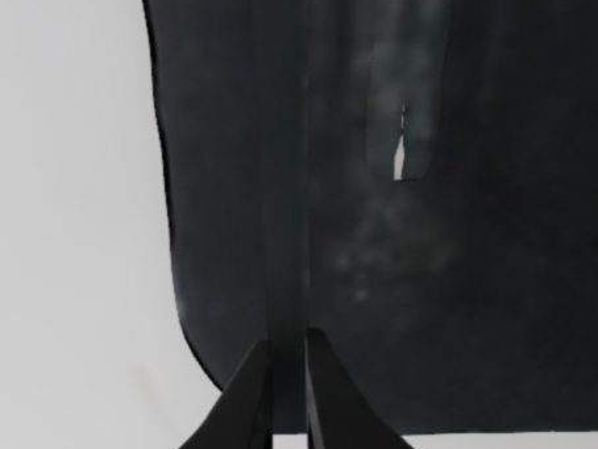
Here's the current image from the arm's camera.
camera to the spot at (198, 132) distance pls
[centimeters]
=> 12.6
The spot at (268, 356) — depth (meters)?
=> 0.102
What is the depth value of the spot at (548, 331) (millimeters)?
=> 161
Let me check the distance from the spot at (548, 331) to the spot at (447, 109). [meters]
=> 0.075
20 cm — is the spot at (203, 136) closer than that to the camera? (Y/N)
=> Y.
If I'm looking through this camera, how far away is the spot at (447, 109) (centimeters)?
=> 12.6
